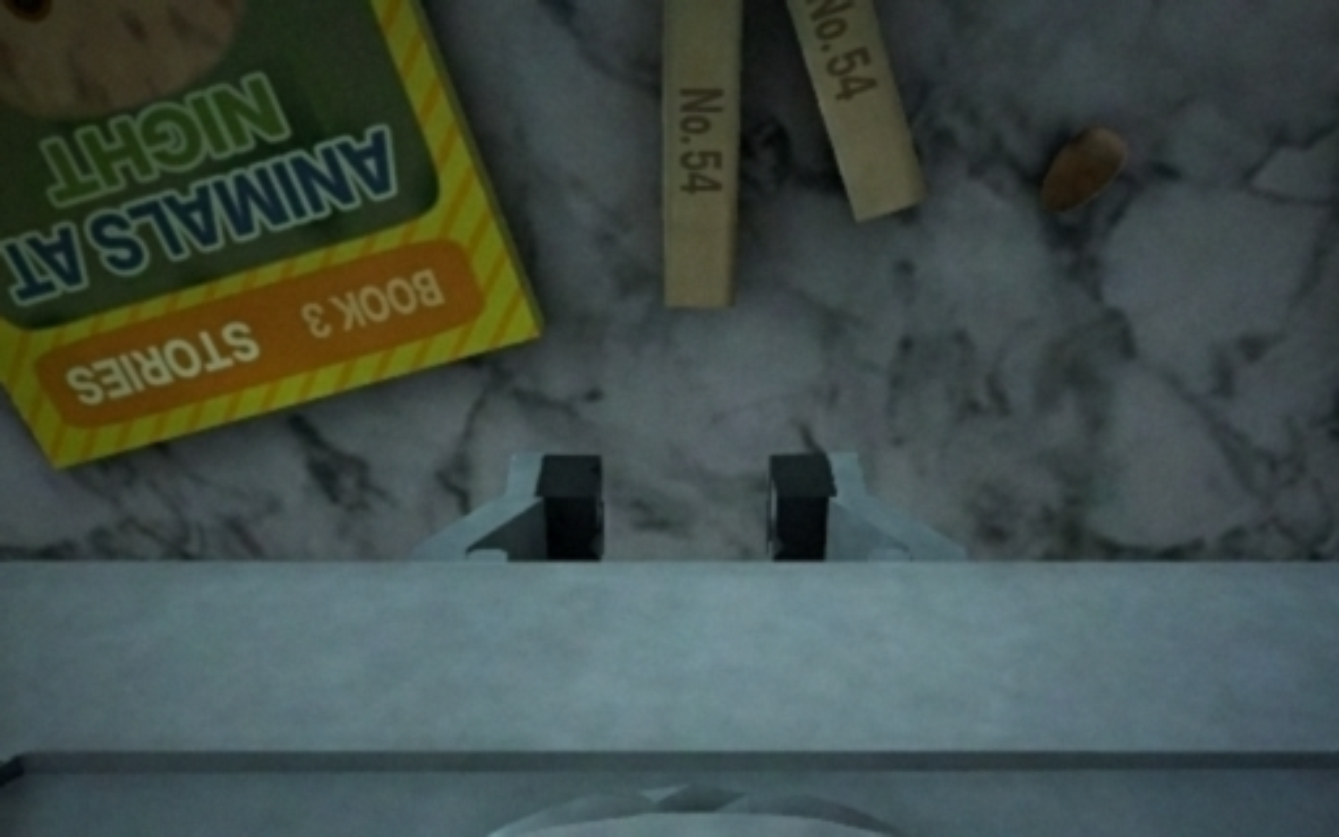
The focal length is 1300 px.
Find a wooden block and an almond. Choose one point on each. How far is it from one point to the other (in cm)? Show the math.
Wooden block: at (710, 255), depth ≈ 27.7 cm
Almond: at (1063, 194), depth ≈ 28.9 cm
Gap in the image plane ≈ 8.0 cm
Depth gap = 28.9 - 27.7 = 1.2 cm
Total distance = √(gap in the image plane² + depth gap²) = √(8.0² + 1.2²) = 8.1 cm
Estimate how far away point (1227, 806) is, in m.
0.132
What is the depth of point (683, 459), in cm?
33.1
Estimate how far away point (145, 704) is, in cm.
14.2
